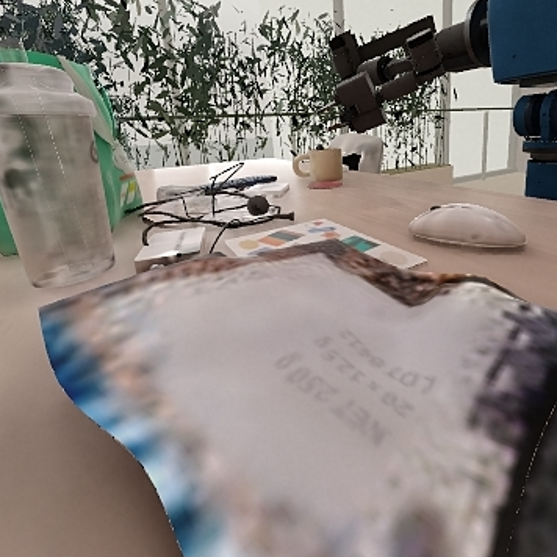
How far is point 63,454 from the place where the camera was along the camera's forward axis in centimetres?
19.2

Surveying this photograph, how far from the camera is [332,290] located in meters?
0.237

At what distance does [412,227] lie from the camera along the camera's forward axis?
36.4cm

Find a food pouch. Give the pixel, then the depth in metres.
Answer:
(371,523), 0.112 metres

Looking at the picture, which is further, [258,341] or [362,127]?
[362,127]

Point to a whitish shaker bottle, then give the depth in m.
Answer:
(68,249), 0.357 m

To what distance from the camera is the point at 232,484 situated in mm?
128

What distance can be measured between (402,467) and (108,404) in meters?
0.115

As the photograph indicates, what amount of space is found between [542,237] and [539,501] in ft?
1.081

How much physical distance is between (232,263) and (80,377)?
109 millimetres

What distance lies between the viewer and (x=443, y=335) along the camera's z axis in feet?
0.606

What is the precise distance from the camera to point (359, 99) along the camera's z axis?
0.680 m

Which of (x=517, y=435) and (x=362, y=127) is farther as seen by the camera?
(x=362, y=127)

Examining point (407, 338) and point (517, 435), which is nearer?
point (517, 435)

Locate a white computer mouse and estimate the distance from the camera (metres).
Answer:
(452,219), 0.319 metres

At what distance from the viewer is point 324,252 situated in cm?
29.9

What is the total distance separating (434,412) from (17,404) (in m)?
0.220

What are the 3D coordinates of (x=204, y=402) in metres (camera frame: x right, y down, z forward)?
(-0.024, 0.044, 0.154)

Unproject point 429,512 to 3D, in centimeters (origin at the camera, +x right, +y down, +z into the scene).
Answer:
(5.0, 6.8, 11.2)

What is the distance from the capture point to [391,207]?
0.509 meters
